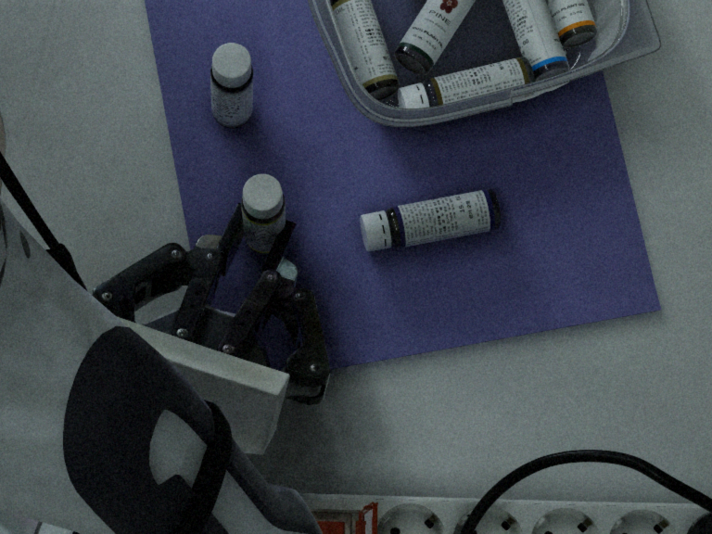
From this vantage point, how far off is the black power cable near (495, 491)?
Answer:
992 millimetres
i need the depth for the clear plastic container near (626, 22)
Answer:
1088 millimetres
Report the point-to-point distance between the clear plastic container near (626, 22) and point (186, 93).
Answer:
257 millimetres
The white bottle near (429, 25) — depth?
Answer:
1118 millimetres
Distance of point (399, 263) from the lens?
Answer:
1106 millimetres
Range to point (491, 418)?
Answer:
1086 millimetres
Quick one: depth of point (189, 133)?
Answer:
1120 millimetres
